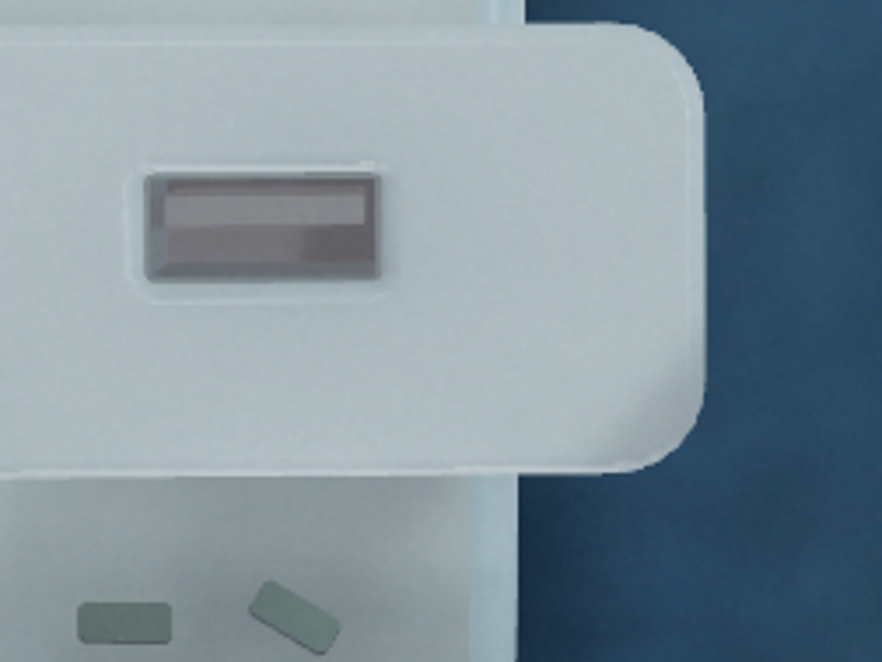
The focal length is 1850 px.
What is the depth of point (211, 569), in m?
0.156
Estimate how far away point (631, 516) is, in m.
0.185
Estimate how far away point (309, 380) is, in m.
0.103
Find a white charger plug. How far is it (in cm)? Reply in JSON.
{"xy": [498, 222], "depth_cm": 10.3}
